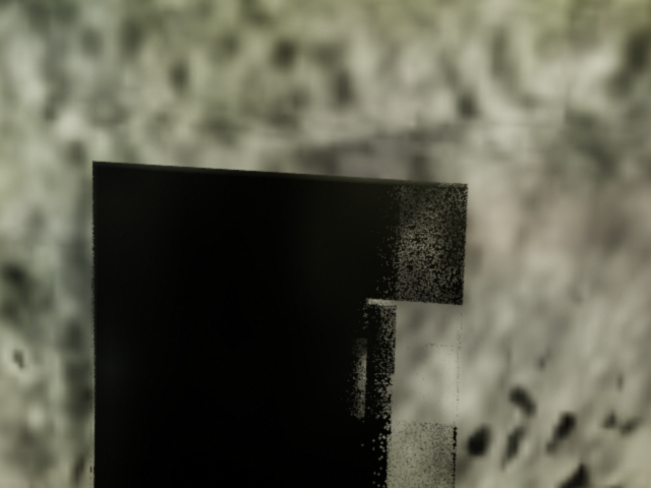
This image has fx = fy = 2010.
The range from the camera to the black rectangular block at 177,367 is 37.6 cm.
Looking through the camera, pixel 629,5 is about 34.8 cm away.
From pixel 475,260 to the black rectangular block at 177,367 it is 6.0 cm.
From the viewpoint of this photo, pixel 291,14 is 35.9 cm away.
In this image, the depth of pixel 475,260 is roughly 36.2 cm.
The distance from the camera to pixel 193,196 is 36.9 cm.
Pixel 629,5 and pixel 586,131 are 2.3 cm apart.
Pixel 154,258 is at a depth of 37.3 cm.
